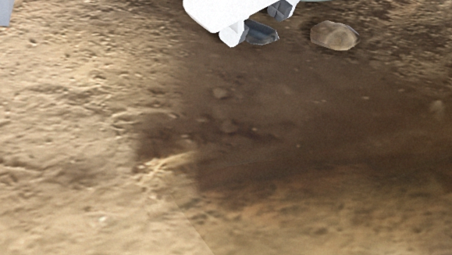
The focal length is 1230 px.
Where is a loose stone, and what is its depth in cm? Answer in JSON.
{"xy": [322, 36], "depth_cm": 105.2}
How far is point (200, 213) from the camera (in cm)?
84.7
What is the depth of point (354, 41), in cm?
106.0
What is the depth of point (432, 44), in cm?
107.5
